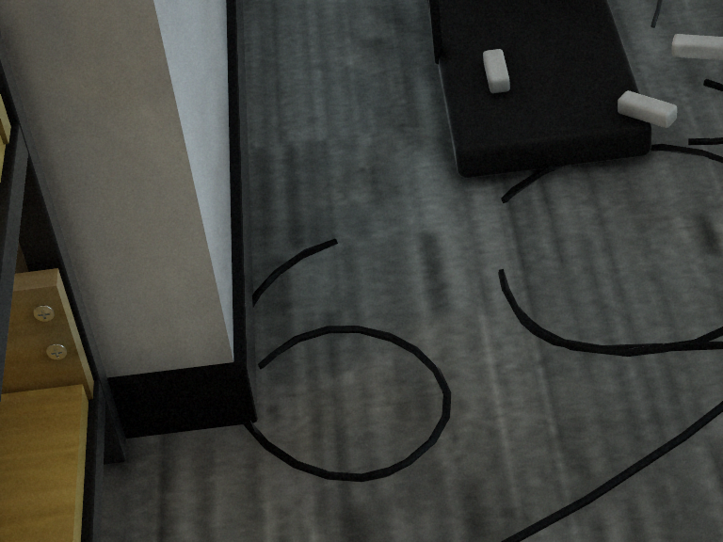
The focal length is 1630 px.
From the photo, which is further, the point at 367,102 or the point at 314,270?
the point at 367,102

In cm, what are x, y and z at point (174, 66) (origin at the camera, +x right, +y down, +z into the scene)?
(-10.7, -11.8, 93.7)

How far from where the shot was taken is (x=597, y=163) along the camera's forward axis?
125.3 cm

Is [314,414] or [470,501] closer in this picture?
[470,501]

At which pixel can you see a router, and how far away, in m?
(514,63), 1.308 m

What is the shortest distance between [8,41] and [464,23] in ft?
1.818

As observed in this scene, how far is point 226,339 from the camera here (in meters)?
1.043

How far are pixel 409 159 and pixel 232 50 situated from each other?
0.180 meters

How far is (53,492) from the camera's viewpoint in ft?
3.015

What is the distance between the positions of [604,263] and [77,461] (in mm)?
424

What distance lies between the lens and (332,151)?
130.1 centimetres

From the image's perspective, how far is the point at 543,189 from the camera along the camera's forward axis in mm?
1235

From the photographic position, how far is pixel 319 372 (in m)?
1.113

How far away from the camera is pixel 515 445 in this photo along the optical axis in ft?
3.423

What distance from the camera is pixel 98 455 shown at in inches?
38.38

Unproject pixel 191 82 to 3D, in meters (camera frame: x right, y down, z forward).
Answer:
(-0.106, -0.118, 1.020)

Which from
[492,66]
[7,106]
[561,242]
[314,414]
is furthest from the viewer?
[492,66]

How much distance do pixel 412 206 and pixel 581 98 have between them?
0.159m
